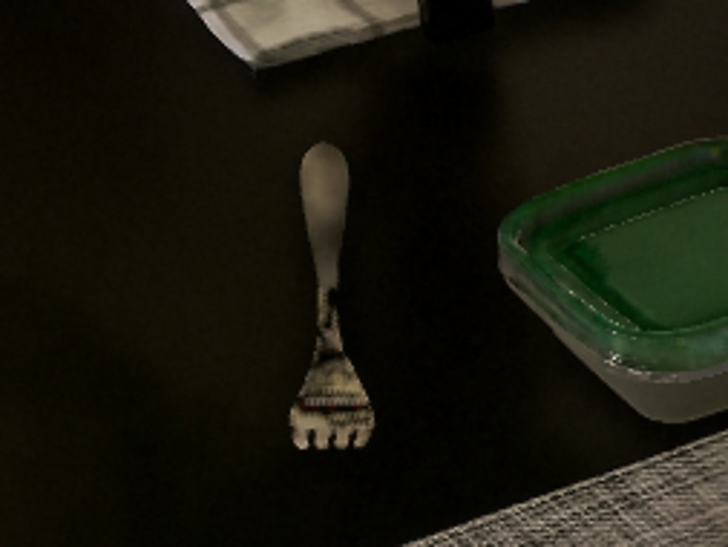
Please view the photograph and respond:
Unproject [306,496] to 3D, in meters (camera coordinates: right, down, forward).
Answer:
(-0.015, 0.058, 1.294)

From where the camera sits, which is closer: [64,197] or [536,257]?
[536,257]

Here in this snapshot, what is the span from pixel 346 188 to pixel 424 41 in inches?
3.65

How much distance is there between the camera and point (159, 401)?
1.34 m

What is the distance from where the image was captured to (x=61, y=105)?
147.8cm

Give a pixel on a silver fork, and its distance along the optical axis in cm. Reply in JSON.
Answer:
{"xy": [352, 413], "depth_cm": 132.4}

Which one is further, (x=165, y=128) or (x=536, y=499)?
(x=165, y=128)

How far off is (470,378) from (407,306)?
0.04 metres

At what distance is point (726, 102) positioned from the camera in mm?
1456

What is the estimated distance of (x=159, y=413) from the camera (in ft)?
4.37

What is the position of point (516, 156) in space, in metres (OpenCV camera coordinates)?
(0.044, -0.034, 1.437)

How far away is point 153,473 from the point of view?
1.31m

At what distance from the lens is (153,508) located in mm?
1294

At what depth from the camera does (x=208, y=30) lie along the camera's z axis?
59.53 inches

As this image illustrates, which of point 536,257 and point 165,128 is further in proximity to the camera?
point 165,128

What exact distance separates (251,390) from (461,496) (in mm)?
79

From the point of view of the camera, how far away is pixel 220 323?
4.491ft

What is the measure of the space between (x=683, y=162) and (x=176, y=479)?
6.76 inches

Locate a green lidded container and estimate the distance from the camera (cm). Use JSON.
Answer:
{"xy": [697, 392], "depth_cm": 130.3}
